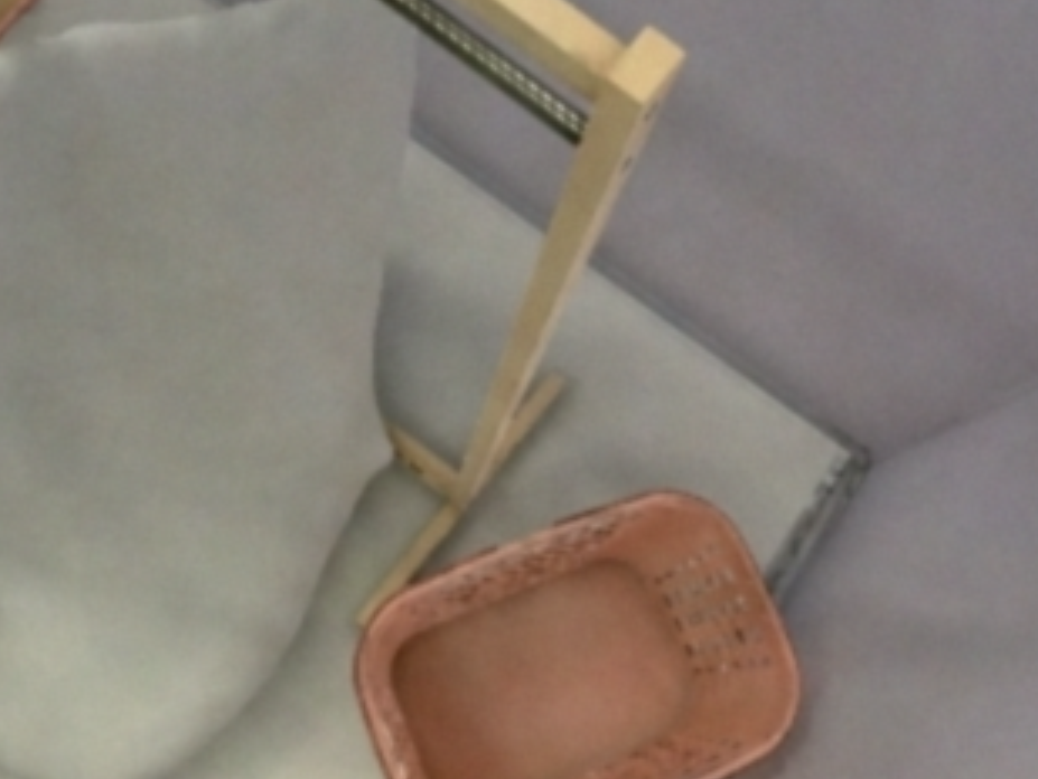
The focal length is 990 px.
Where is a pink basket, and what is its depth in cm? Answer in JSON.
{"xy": [596, 653], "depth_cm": 84.7}
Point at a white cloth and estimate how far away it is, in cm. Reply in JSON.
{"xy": [173, 491], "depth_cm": 72.8}
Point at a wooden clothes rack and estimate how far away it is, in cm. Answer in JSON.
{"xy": [602, 146], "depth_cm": 29.7}
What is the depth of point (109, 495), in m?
0.706
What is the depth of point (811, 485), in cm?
91.4
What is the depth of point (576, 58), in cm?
28.0
